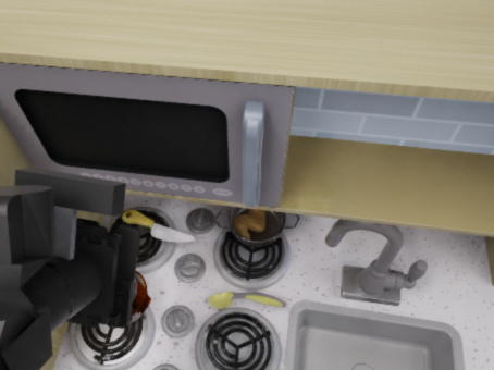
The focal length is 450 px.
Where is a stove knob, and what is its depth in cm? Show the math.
Location: (181, 324)
Endpoints: (166, 321), (189, 321)
Size in the image = 189 - 166 = 23 px
Real size: about 3.6 cm
Distance from the camera = focal length * real size / size in the image = 450 * 3.6 / 23 = 70.4 cm
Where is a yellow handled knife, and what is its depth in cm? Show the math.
Location: (171, 233)
Endpoints: (124, 214), (184, 241)
Size in the image = sqrt((184 - 124)^2 + (241 - 214)^2) = 66 px
Real size: about 12.0 cm
Distance from the camera = focal length * real size / size in the image = 450 * 12.0 / 66 = 81.8 cm
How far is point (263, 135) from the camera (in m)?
0.450
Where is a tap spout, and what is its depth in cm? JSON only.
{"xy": [381, 262], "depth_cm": 65.7}
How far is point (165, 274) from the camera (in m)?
0.778
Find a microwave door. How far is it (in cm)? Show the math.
Location: (164, 153)
Endpoints: (5, 124), (285, 147)
Size in the image = sqrt((285 - 5)^2 + (147 - 124)^2) = 281 px
Real size: about 31.1 cm
Distance from the camera = focal length * real size / size in the image = 450 * 31.1 / 281 = 49.8 cm
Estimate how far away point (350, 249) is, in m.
0.786
